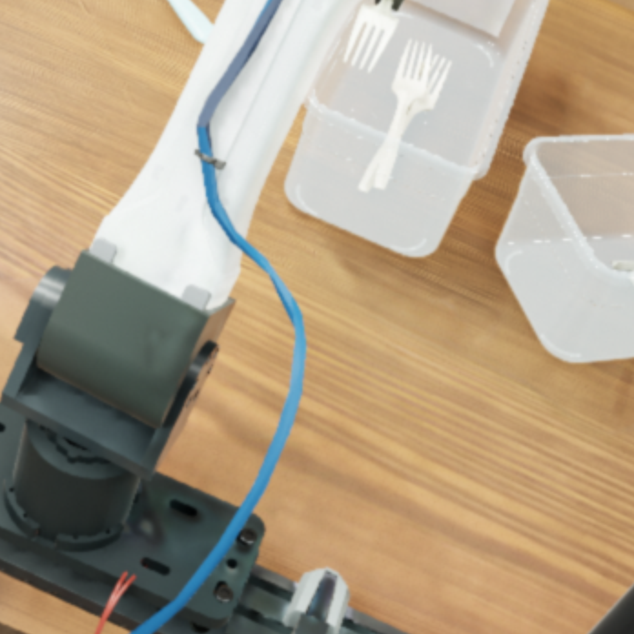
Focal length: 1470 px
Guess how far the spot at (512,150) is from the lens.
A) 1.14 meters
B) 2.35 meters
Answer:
A
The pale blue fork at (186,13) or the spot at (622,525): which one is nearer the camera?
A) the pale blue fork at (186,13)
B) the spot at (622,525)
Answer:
B
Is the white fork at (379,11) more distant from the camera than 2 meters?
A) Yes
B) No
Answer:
B
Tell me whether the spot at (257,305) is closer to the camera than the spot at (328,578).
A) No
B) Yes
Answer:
A
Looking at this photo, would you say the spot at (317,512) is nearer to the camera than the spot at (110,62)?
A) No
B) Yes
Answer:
B
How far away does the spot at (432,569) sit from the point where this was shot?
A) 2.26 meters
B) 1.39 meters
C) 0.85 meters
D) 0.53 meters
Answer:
C
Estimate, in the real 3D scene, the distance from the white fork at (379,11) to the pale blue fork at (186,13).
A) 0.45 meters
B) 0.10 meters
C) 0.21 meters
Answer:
C
